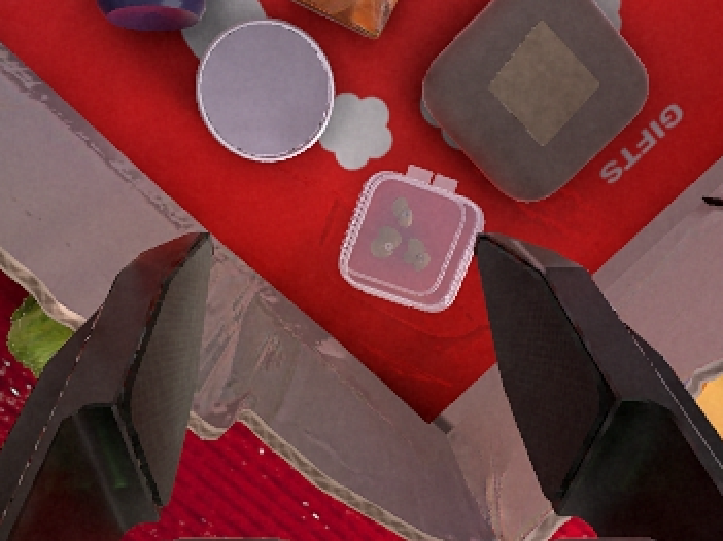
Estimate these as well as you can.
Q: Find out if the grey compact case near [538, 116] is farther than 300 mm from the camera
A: nope
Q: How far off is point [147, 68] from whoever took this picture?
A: 141 mm
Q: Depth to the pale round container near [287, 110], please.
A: 135 mm
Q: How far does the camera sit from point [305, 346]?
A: 154 mm
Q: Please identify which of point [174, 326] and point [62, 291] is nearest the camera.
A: point [174, 326]
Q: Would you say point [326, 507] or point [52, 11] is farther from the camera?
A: point [326, 507]
